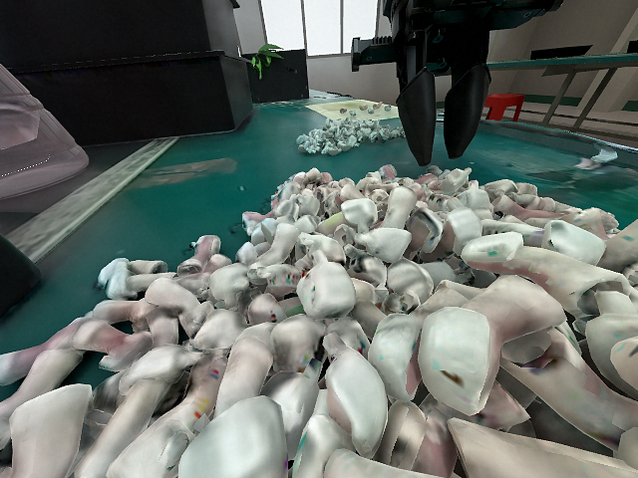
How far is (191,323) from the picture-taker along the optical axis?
2.42 inches

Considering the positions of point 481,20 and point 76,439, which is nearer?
point 76,439

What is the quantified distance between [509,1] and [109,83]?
16.74 inches

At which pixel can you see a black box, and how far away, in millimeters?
(287, 78), 625 millimeters

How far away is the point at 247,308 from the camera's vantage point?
63mm

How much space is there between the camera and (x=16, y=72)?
251mm

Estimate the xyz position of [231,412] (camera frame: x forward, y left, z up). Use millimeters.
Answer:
(27, 12, -23)

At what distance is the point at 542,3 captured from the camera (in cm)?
11.3

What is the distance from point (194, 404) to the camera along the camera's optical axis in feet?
0.137

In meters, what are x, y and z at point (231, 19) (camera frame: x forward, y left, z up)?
(0.408, 0.172, 0.433)

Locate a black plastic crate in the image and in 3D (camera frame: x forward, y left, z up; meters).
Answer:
(113, 109), at (0.296, 0.294, 0.186)

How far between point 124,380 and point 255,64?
0.772 meters

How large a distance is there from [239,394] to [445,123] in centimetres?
18.2

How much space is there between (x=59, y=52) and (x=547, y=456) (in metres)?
0.494

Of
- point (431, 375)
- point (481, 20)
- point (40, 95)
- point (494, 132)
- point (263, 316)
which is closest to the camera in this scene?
point (431, 375)

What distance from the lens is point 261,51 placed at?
1.870 ft

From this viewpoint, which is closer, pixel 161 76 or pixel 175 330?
pixel 175 330

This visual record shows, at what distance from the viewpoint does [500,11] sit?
0.114 meters

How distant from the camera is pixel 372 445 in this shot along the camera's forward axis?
2.6cm
